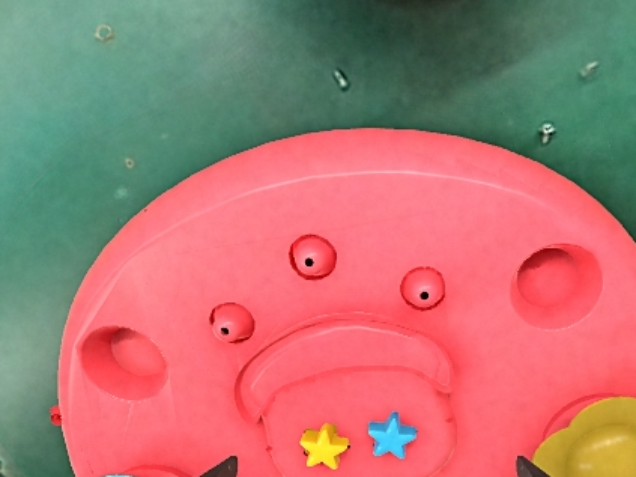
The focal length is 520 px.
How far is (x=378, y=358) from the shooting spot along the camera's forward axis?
0.230 meters

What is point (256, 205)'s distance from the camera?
22.9cm

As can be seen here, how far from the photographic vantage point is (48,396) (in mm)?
304

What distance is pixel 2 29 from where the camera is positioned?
265 millimetres

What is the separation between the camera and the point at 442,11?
230 millimetres

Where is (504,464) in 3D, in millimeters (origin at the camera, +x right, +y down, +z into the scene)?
(97, 116, 240)

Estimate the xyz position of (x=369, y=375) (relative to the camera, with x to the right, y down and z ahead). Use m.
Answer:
(0.025, 0.065, 0.233)

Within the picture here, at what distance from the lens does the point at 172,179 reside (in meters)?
0.265

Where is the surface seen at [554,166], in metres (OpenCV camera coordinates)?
(0.109, -0.031, 0.232)

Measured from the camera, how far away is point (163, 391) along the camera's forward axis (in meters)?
0.261

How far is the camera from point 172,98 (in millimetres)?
258

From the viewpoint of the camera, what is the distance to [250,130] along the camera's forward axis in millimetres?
254
